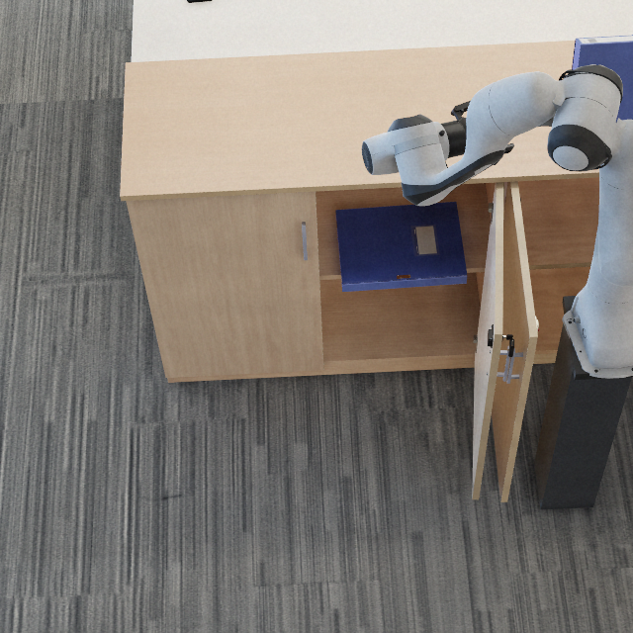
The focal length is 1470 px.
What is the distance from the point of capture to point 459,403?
4.079 meters

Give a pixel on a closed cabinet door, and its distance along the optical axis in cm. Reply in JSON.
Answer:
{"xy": [225, 262], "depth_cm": 362.9}

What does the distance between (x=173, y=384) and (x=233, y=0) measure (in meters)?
1.074

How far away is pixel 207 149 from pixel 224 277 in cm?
37.6

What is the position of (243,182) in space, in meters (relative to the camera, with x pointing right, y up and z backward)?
(-0.168, 0.310, -3.393)

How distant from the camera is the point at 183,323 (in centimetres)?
385.4

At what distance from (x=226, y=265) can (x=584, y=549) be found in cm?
119.4

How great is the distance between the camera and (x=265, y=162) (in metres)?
3.423

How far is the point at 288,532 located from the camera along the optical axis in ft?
12.730

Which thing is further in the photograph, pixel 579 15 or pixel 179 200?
pixel 579 15

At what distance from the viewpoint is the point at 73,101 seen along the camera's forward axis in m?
4.726

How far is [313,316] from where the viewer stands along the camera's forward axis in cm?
384.8

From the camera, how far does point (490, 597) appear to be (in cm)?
376.5

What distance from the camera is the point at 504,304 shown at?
3.591m

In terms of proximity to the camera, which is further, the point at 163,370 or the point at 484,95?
the point at 163,370

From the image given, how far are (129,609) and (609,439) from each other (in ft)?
4.250

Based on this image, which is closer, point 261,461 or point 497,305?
point 497,305

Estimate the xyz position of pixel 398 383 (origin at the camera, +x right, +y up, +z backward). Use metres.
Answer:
(0.229, -0.187, -4.119)
